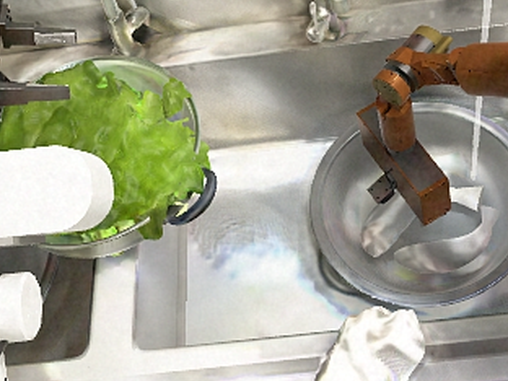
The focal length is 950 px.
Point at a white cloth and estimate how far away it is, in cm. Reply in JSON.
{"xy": [388, 349], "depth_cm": 99.5}
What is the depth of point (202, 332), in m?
1.304
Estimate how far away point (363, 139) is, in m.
1.326
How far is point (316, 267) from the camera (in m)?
1.357
